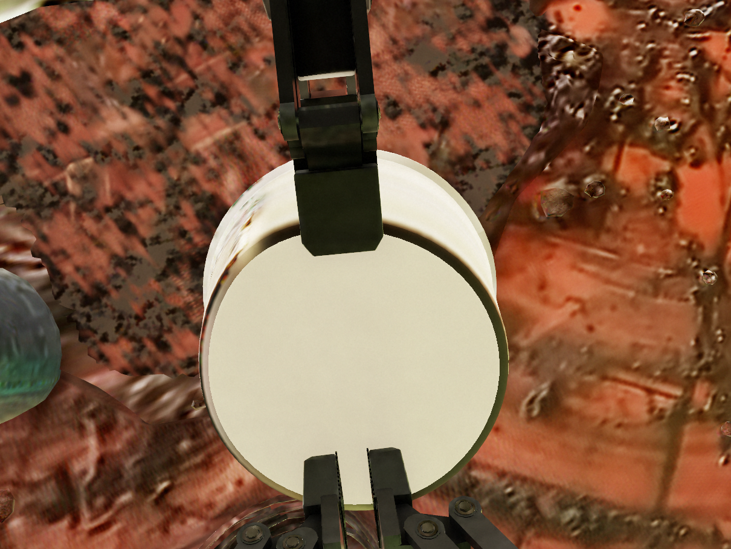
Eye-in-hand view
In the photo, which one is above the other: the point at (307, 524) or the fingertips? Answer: The fingertips
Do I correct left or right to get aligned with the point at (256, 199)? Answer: left
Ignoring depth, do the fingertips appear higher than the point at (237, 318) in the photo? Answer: Nope
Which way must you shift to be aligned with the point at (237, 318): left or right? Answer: left
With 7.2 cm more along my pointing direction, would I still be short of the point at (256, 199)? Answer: Nope
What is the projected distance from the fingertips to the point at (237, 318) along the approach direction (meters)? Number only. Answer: 0.006
